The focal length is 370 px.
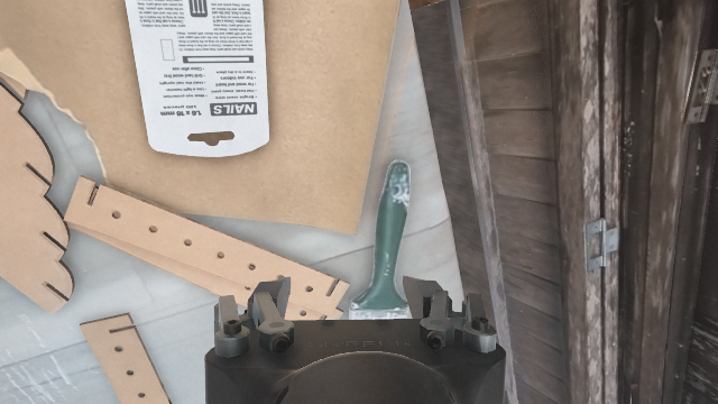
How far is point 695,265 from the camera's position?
50.8 centimetres

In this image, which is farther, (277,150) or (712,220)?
(712,220)

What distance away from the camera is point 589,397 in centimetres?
64.2

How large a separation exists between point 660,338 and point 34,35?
30.75 inches

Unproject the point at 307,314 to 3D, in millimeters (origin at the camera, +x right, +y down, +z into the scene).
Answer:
(-41, 91, 300)

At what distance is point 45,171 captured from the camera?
0.230 m

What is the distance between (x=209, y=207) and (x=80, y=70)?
108 millimetres

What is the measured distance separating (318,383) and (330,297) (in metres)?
0.219

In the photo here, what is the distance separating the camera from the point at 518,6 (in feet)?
1.667

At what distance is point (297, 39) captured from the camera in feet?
0.757

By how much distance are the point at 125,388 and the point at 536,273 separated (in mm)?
629

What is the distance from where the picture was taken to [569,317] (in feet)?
1.997

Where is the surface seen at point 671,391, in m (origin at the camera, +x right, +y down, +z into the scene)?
(0.506, 0.306, 0.602)

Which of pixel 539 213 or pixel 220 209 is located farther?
pixel 539 213

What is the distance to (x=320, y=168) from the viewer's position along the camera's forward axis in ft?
0.848

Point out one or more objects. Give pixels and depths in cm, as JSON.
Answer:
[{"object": "brown holed strip", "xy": [204, 245], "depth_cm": 26.3}, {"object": "green handled paint brush", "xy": [376, 306], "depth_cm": 29.8}, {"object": "white blister card pack", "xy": [215, 70], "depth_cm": 22.1}]

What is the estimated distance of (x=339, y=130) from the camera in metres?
0.249
